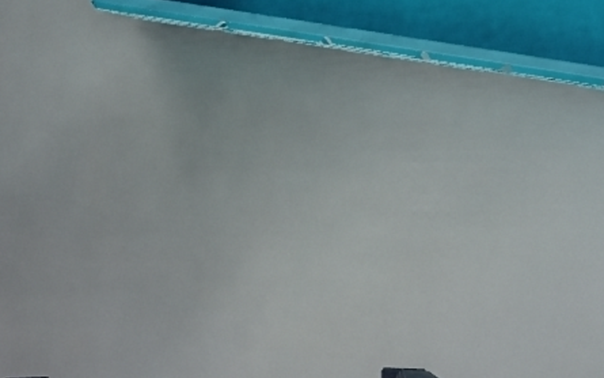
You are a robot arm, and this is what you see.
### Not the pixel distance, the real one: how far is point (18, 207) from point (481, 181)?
Around 62 millimetres

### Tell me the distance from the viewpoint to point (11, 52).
Around 147 millimetres

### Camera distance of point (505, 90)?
Around 149 millimetres

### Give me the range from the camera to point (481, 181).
Around 151 millimetres

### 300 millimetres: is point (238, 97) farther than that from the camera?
No

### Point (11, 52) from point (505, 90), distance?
Around 66 millimetres

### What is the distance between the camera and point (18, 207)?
Around 149 millimetres

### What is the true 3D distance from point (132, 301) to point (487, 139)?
Around 53 millimetres

